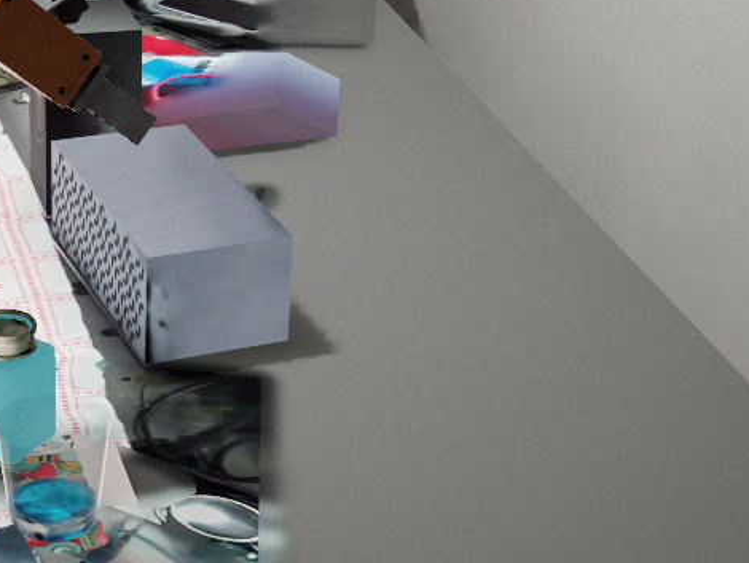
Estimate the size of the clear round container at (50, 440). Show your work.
Actual size ≈ 10.1 cm
Opposite edges: (52, 393), (52, 542)
Apparent size = 542 - 393 = 149 px
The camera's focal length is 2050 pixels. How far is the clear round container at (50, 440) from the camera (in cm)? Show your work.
Distance from the camera = focal length * actual size / apparent size = 2050 * 10.1 / 149 = 139.0 cm
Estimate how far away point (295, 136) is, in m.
1.988
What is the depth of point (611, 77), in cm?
215.3
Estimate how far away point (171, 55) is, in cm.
209.7
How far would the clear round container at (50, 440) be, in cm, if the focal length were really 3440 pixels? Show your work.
Distance from the camera = focal length * actual size / apparent size = 3440 * 10.1 / 149 = 233.2 cm
